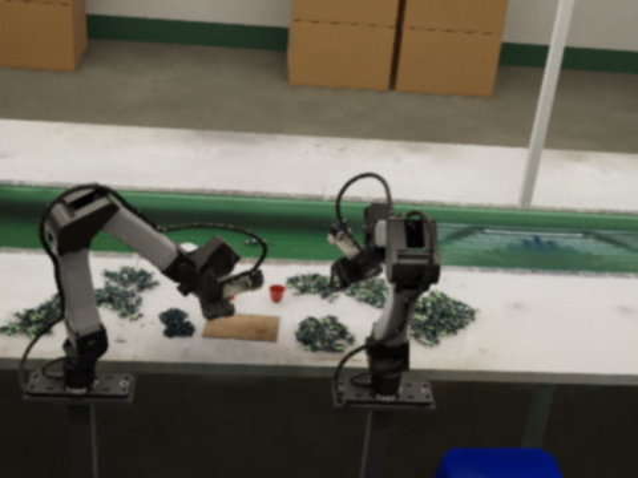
point (229, 347) z-depth - 2.11 metres.
camera range to point (61, 252) - 1.75 metres.
point (346, 248) depth (from camera) - 2.13 metres.
farther-by point (319, 229) vs the brown board near (223, 329) - 0.45 metres.
distance from point (61, 252) to the brown board near (223, 329) - 0.51 metres.
